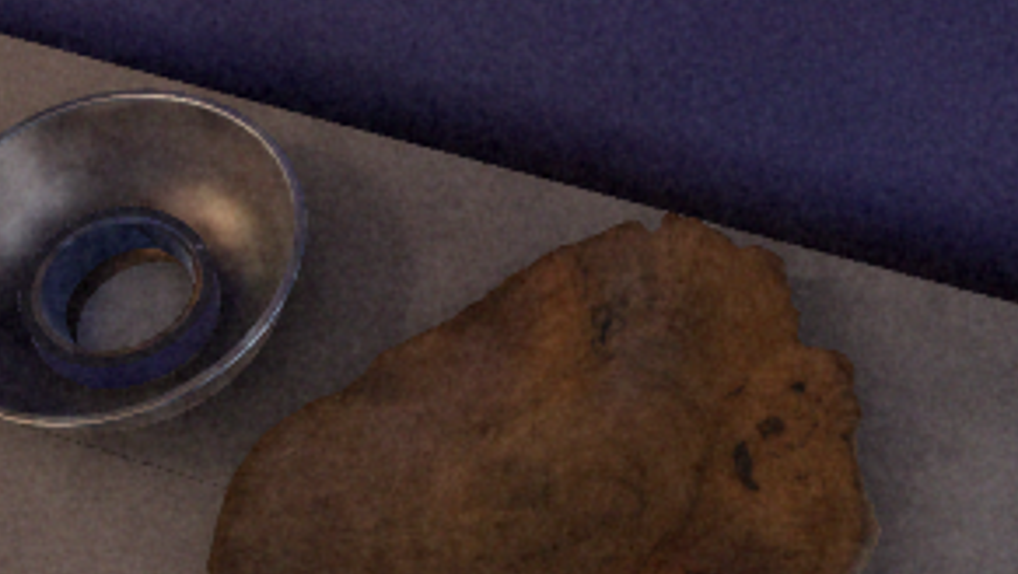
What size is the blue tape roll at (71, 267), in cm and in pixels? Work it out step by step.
Physical span: about 9.6 cm
Opposite edges: (32, 340), (209, 252)
Apparent span = sqrt((209 - 32)^2 + (340 - 252)^2) = 198 px
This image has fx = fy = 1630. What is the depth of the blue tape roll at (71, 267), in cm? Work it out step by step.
Distance = focal length * physical span / apparent span = 1630 * 9.6 / 198 = 79.0 cm
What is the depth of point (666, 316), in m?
0.831
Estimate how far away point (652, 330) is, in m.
0.823
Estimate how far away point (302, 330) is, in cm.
86.1
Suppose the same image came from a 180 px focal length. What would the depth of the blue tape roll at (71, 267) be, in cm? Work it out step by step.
Distance = focal length * physical span / apparent span = 180 * 9.6 / 198 = 8.7 cm
